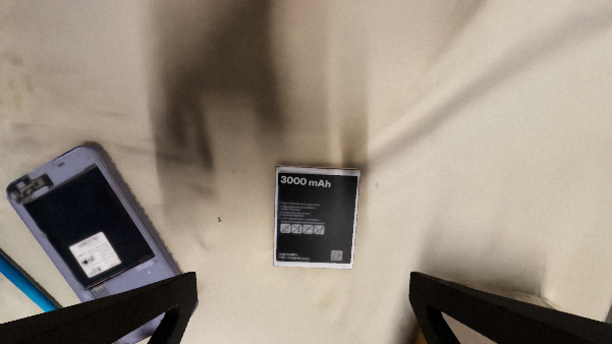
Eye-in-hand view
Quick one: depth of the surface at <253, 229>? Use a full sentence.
The surface at <253, 229> sits 7.1 inches from the camera.
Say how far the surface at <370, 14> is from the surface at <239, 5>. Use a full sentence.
From the surface at <370, 14> to the surface at <239, 5> it is 3.5 inches.
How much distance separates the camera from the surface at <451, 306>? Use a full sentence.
Looking through the camera, the surface at <451, 306> is about 3.1 inches away.
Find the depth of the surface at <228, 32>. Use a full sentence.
The depth of the surface at <228, 32> is 6.2 inches.
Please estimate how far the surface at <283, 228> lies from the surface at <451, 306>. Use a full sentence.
The segment joining the surface at <283, 228> and the surface at <451, 306> has a length of 4.6 inches.
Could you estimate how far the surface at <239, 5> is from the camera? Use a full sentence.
Seen from the camera, the surface at <239, 5> lies at a depth of 6.1 inches.
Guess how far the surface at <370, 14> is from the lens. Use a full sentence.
The camera sees the surface at <370, 14> at a depth of 6.2 inches.
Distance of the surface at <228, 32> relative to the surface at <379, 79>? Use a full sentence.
The segment joining the surface at <379, 79> and the surface at <228, 32> has a length of 4.3 inches.
